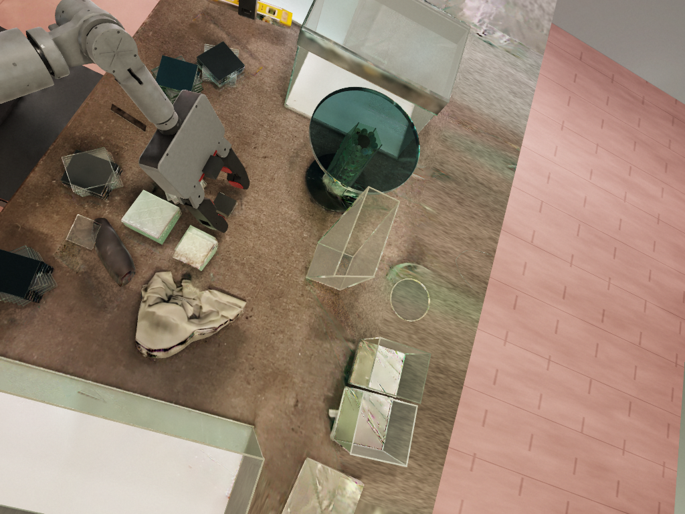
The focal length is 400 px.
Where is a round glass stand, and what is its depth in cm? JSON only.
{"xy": [361, 120], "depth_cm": 89.0}
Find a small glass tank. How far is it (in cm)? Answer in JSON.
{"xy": [368, 423], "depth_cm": 99.6}
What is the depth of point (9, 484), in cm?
77.8
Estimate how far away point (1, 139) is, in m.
1.21
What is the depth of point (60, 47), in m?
0.54
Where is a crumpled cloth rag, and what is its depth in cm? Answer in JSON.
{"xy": [158, 322], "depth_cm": 88.7}
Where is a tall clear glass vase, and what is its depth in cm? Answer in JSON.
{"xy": [344, 243], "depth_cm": 75.7}
